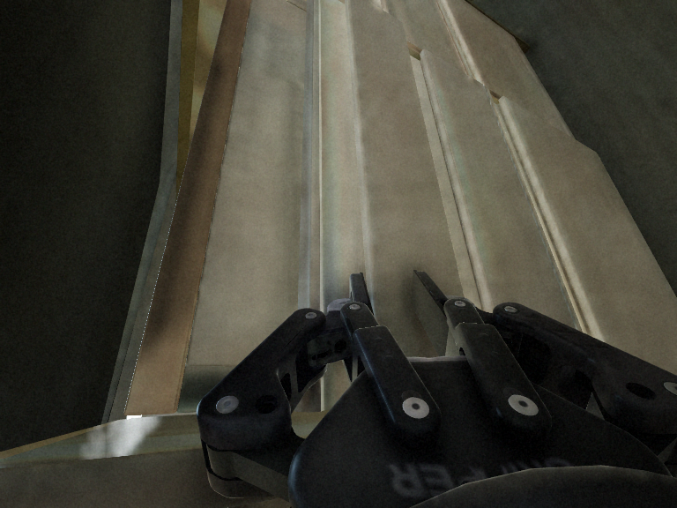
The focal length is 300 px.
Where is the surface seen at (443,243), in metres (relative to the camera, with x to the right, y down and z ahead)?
(0.075, -0.007, 0.209)

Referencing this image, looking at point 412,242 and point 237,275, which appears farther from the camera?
point 412,242

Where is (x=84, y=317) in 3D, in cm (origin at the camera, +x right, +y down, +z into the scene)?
(-49.7, 12.5, 57.7)

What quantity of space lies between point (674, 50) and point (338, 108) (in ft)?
2.267

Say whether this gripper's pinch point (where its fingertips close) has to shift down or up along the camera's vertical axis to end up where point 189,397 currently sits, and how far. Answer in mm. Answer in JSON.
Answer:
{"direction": "down", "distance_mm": 44}

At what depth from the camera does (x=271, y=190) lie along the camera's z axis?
19.7cm

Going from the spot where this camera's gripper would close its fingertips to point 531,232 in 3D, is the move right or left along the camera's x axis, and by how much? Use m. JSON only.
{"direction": "right", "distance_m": 0.167}

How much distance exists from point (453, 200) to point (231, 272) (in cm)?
21.6

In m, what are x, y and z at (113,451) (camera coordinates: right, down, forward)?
(-0.085, 0.074, 0.111)

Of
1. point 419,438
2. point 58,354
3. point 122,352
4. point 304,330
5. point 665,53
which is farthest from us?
point 122,352

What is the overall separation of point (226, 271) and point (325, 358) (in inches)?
3.04

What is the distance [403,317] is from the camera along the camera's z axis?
16.6 cm

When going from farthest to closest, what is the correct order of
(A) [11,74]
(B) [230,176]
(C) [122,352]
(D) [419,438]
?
(C) [122,352], (A) [11,74], (B) [230,176], (D) [419,438]

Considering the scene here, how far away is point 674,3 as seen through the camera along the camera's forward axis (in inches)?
20.77

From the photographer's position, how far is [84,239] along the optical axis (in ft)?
1.662

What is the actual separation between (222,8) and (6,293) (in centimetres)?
39.6

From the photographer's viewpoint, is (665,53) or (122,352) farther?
(122,352)

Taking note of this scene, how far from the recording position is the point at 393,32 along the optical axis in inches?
12.47

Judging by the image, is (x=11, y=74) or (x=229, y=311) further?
(x=11, y=74)

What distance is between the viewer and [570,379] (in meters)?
0.107

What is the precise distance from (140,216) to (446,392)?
1047 millimetres

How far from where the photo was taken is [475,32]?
0.592 m

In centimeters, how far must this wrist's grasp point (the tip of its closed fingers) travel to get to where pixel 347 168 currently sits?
9.6

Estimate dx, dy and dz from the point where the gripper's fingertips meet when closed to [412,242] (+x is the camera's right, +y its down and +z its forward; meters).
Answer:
(0.020, -0.027, 0.024)

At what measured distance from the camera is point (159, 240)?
4.305ft

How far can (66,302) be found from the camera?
1.585 ft
